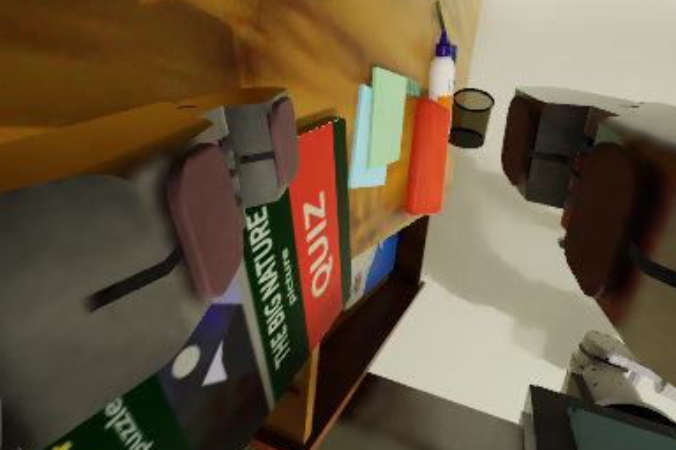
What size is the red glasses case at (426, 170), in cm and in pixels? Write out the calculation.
Physical size ≈ 16.3 cm
Opposite edges: (422, 215), (433, 100)
Apparent size = √((433 - 422)² + (215 - 100)²) = 116 px
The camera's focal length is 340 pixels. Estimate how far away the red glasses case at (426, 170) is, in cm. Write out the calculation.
Depth = focal length · physical size / apparent size = 340 · 16.3 / 116 = 47.8 cm
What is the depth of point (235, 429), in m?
0.203
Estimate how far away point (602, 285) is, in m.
0.064
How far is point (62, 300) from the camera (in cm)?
4.5
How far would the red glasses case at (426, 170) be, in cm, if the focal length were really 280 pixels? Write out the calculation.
Depth = focal length · physical size / apparent size = 280 · 16.3 / 116 = 39.3 cm
